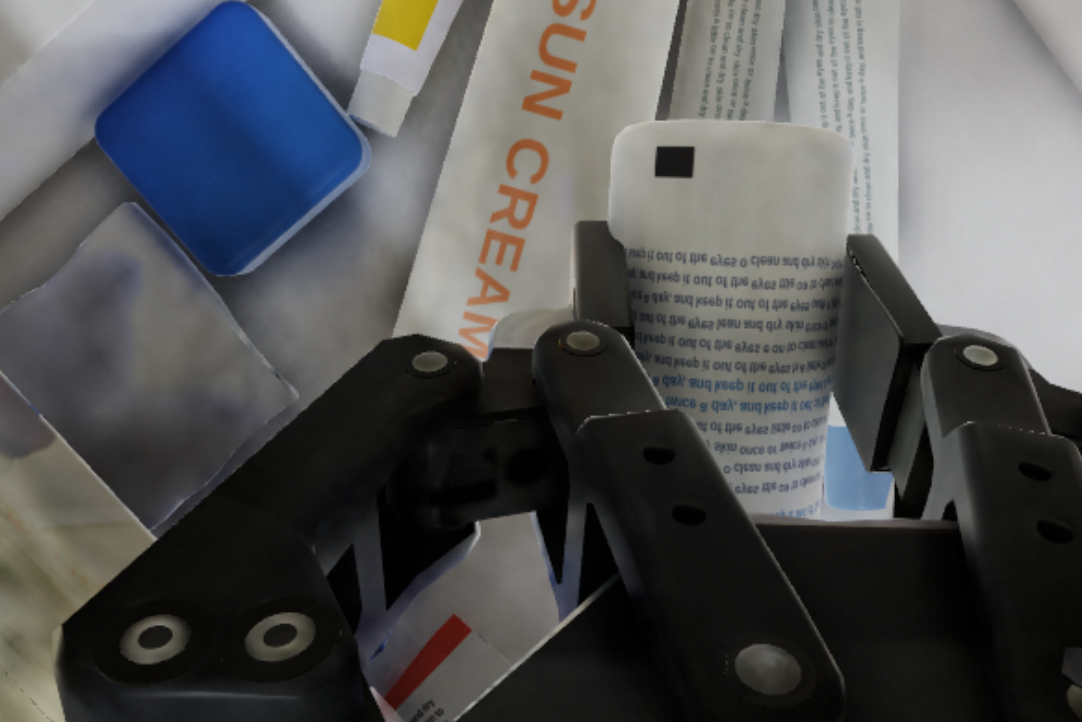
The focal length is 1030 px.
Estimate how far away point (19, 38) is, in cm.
18.2
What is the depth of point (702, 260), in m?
0.15
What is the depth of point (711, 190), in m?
0.14
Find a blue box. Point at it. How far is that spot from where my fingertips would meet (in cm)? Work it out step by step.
Where the fingertips would meet: at (718, 277), depth ≈ 17.1 cm
Blue box: at (258, 127), depth ≈ 21.9 cm
Forward = object depth − fingertip depth = 21.9 − 17.1 = 4.8 cm
Right of the fingertips ≈ -9.0 cm
Down from the fingertips ≈ -3.7 cm
Straight-line distance = √(forward² + right² + down²) = √(4.8² + (-9.0)² + (-3.7)²) = 10.9 cm
